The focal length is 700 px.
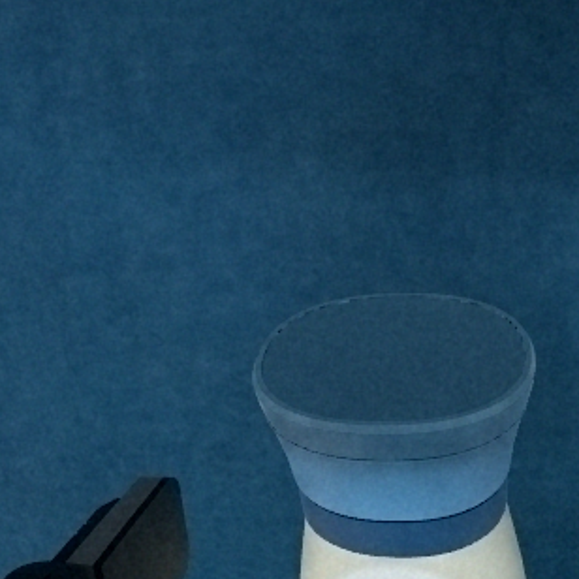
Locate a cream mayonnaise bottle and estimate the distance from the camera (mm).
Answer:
(390, 553), 150 mm

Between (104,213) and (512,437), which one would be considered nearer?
(512,437)

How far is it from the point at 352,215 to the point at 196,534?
239 millimetres

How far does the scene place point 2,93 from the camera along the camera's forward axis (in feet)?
1.034

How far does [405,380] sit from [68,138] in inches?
9.43

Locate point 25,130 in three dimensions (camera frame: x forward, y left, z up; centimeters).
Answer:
(32.2, 13.0, 7.7)

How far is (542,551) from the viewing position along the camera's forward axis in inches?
15.34

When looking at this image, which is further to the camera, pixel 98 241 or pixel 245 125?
pixel 98 241

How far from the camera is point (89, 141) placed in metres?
0.319

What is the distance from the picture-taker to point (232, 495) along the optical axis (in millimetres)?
407

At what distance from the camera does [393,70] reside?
28.0cm

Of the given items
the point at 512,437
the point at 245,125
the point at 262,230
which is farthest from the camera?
the point at 262,230

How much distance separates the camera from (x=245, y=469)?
39.5cm

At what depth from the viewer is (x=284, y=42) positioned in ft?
0.929

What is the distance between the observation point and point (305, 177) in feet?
1.013

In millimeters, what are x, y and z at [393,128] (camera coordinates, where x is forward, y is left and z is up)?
(291, -43, 68)

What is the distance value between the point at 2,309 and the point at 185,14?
190mm

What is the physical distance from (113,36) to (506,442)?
0.807 feet
